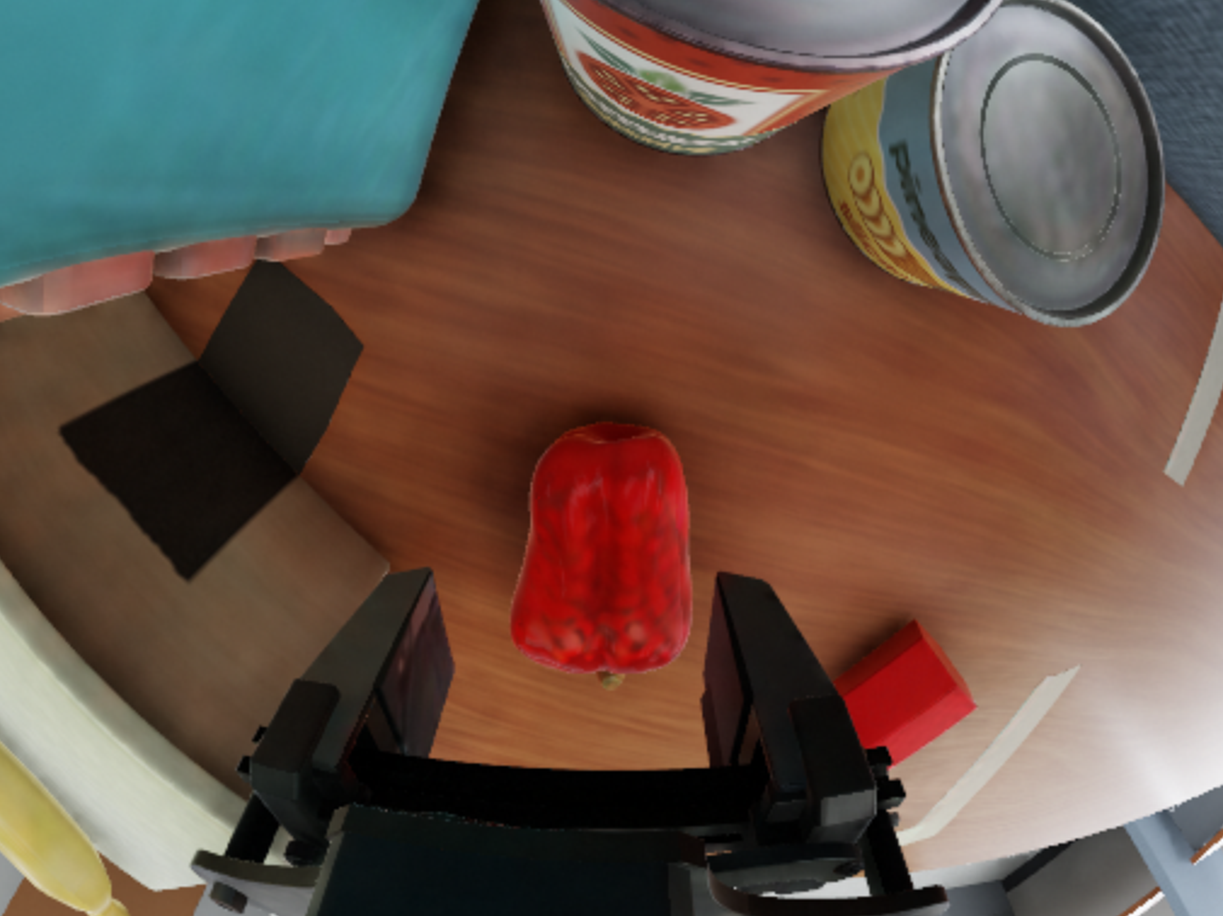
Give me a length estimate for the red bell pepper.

6.3 cm.

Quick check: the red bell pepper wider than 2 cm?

Yep.

